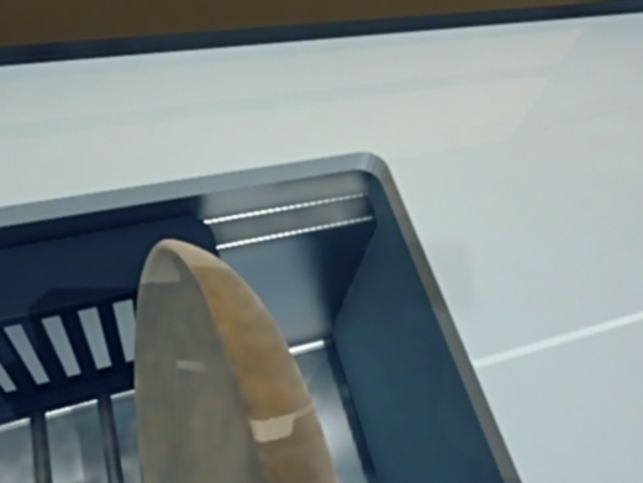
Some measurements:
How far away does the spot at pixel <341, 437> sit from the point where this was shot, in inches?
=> 16.0
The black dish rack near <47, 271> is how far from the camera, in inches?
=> 9.5
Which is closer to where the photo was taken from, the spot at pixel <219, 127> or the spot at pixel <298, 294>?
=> spot at pixel <219, 127>
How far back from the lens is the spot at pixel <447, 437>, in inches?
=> 9.9
